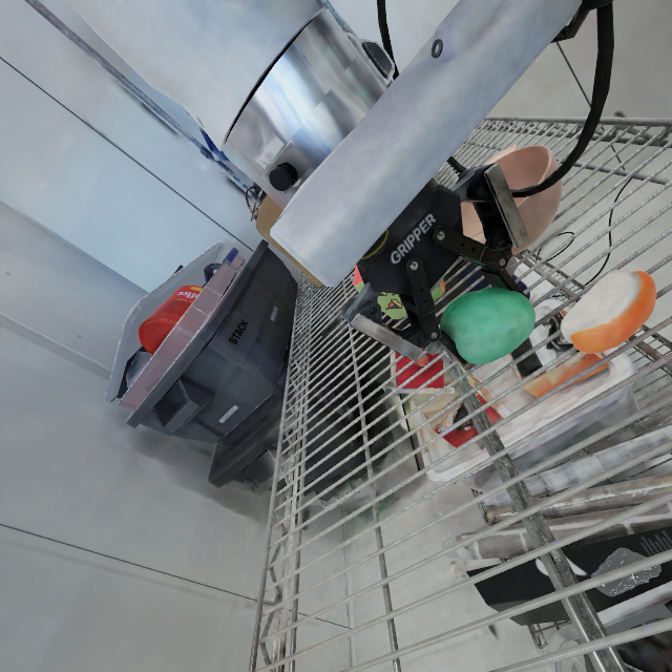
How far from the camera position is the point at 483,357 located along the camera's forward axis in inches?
10.09

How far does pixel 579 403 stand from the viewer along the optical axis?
606mm

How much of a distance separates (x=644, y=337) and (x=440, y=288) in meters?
0.200

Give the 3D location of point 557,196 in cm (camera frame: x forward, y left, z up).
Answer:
(29.5, -19.3, 12.1)

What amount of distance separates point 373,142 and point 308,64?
0.059 meters

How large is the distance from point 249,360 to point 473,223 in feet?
1.939

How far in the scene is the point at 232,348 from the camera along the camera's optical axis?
78.7 centimetres

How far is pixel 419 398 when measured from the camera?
730mm

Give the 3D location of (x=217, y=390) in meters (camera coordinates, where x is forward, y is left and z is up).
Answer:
(0.838, 0.293, -0.134)

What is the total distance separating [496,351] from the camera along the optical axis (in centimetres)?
25.0

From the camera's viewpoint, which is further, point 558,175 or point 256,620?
point 256,620

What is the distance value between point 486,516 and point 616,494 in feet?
0.799

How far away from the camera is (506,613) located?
180 millimetres

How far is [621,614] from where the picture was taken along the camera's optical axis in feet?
1.503

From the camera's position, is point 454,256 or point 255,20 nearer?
point 255,20

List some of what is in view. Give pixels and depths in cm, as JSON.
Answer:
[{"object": "green ball", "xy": [490, 312], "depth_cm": 24.6}]

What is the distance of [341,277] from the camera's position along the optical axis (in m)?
0.133

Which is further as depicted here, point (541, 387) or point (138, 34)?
point (541, 387)
